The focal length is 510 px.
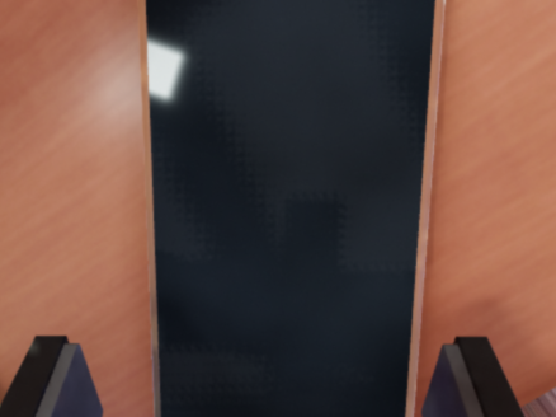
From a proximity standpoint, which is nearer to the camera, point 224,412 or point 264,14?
point 264,14

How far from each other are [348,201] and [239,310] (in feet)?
0.139

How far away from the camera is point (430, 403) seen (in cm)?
11.7

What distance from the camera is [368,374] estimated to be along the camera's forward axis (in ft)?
0.459

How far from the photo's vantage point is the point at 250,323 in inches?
5.52

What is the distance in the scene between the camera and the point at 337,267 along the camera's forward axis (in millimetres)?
135

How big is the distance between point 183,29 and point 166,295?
2.77 inches

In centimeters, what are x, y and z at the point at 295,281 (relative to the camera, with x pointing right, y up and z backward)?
(0.5, -2.0, -13.7)

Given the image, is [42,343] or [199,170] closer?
[42,343]

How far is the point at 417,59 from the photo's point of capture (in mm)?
123

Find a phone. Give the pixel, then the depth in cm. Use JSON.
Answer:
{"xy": [251, 370], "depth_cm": 14.3}

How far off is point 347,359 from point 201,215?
2.20 inches

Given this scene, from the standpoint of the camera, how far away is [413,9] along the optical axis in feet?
0.397

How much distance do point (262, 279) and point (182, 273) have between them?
0.022 metres

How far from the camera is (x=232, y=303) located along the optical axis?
0.458 feet

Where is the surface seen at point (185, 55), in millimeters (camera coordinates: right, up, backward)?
(-23, 38, -128)

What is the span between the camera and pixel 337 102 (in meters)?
0.127

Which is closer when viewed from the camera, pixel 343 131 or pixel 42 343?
pixel 42 343
